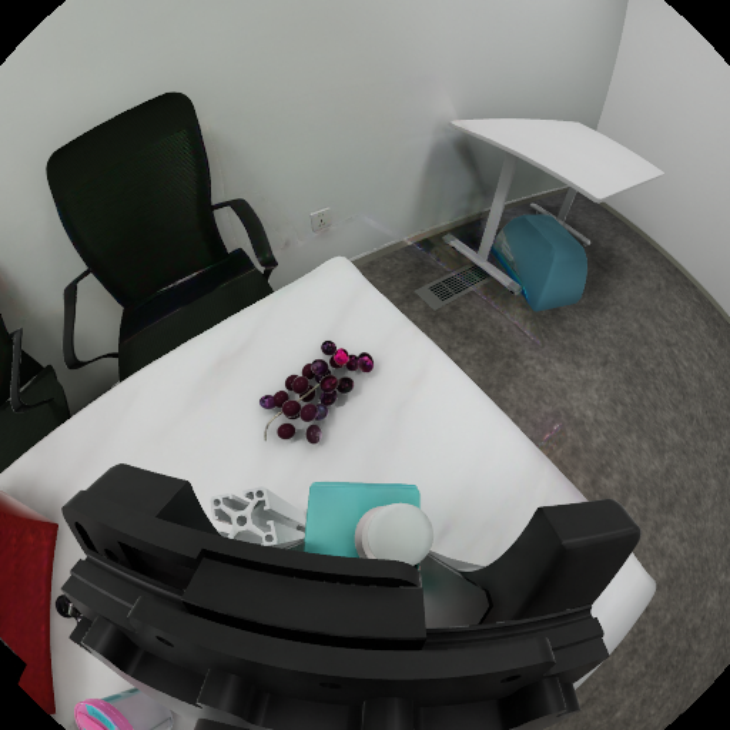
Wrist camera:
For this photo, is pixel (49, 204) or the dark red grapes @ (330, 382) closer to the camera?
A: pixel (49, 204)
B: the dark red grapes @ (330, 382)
B: the dark red grapes @ (330, 382)

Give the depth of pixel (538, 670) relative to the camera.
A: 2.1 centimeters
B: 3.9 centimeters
A: 2.1 centimeters

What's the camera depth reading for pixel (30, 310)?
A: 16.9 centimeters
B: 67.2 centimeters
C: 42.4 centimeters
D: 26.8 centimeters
B: 67.2 centimeters

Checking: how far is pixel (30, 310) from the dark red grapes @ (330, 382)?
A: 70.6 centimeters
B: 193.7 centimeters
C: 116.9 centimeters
C: 116.9 centimeters

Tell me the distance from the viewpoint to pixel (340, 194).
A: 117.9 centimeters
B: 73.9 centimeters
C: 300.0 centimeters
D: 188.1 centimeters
A: 117.9 centimeters

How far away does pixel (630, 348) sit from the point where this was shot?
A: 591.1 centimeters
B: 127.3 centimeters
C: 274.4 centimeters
B: 127.3 centimeters

